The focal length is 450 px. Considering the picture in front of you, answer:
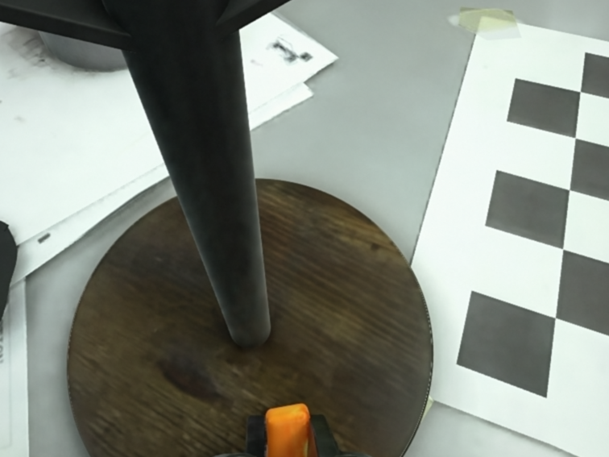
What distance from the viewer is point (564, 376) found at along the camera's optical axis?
21.6 cm

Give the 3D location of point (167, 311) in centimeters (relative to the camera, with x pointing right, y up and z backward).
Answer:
(-6.6, -4.0, -20.8)

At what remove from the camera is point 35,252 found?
0.23m

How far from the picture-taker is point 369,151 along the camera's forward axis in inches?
11.05

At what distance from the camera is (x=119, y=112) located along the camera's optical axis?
0.28 meters

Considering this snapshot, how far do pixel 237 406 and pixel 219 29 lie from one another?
0.17 m

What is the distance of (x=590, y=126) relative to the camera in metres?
0.29

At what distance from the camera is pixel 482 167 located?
0.28m

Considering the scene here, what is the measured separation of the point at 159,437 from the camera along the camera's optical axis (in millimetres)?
181

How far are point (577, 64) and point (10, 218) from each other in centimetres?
37.3

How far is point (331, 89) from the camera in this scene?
0.31m

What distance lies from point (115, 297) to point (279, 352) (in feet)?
0.28

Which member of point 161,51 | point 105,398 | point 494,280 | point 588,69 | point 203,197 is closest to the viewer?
point 161,51

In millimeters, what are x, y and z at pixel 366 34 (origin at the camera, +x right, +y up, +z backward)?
(45, 142, -334)

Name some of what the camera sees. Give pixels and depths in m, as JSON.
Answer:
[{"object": "paper sheet", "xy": [27, 251], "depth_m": 0.232}]

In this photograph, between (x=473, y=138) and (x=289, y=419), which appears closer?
(x=289, y=419)

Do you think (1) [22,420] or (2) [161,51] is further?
(1) [22,420]
